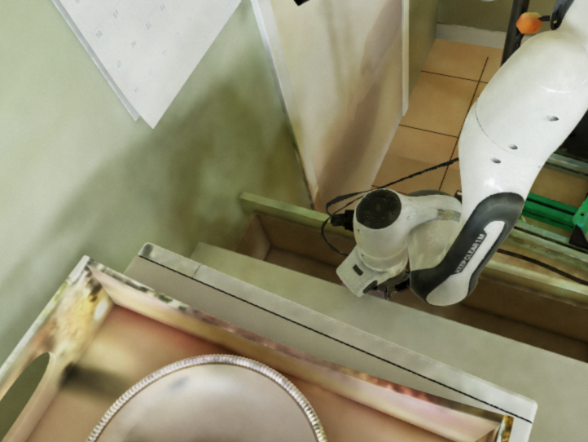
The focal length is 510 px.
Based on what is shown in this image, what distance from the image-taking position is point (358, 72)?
5.399 ft

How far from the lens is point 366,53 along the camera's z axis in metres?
1.660

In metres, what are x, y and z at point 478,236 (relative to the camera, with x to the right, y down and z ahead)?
(0.236, 0.020, 0.634)

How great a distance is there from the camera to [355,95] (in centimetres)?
167.4

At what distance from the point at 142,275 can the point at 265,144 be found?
1.984 ft

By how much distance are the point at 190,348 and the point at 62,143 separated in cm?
32.1

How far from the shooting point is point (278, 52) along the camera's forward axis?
1.118 metres

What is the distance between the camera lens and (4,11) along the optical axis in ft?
1.917

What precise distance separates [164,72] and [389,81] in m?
1.365

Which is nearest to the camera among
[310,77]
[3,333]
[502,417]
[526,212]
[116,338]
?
[502,417]

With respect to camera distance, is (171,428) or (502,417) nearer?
(502,417)

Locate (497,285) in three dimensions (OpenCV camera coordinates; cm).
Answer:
(39.8, 12.5, 96.5)

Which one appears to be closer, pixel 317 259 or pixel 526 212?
pixel 526 212

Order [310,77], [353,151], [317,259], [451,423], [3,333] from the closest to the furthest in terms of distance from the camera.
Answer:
[451,423] < [3,333] < [317,259] < [310,77] < [353,151]

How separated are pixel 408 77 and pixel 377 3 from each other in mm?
638

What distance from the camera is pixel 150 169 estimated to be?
0.864 metres

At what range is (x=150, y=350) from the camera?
608 mm

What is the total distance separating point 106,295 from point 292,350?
0.254 metres

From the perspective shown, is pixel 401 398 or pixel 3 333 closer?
pixel 401 398

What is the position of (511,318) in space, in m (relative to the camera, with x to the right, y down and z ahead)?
(0.469, 0.210, 1.061)

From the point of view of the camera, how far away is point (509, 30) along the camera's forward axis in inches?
41.76

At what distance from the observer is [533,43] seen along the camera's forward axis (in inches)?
19.98

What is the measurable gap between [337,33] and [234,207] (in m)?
0.598
